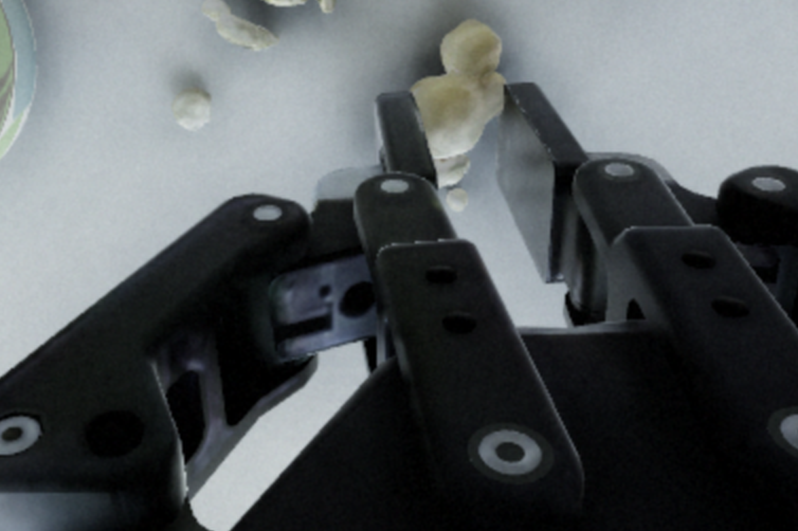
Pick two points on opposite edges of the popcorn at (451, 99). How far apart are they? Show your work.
Actual span ≈ 1.5 cm
Edge pixels: (419, 80), (488, 121)
Span in the image = √((488 - 419)² + (121 - 80)²) = 80 px
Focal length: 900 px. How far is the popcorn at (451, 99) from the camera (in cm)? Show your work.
Depth = focal length · actual span / span in the image = 900 · 1.5 / 80 = 16.9 cm
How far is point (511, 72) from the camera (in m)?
0.177
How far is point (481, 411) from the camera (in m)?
0.079
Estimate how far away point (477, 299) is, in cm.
9.4
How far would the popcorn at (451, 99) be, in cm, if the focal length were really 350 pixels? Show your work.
Depth = focal length · actual span / span in the image = 350 · 1.5 / 80 = 6.6 cm
